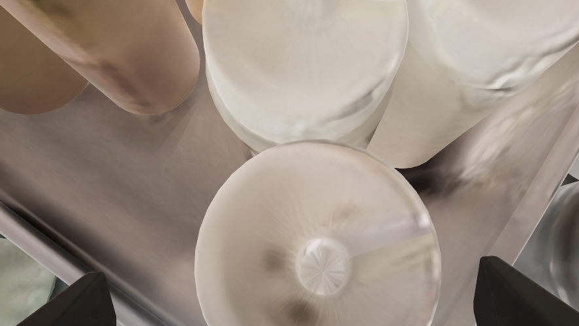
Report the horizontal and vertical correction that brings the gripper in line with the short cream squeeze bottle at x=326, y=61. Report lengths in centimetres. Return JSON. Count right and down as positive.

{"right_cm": 0.7, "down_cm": -3.7}

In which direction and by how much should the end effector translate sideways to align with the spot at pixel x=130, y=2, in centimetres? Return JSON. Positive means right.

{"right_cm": -5.1}

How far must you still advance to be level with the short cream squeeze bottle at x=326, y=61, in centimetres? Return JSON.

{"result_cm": 2.6}

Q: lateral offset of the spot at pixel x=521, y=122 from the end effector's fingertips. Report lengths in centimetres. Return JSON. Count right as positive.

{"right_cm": 7.6}

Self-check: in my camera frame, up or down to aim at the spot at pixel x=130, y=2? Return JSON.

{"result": "up"}

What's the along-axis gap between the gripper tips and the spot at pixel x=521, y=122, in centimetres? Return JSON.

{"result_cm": 8.0}

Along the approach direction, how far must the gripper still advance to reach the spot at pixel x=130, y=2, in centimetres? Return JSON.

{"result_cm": 9.4}

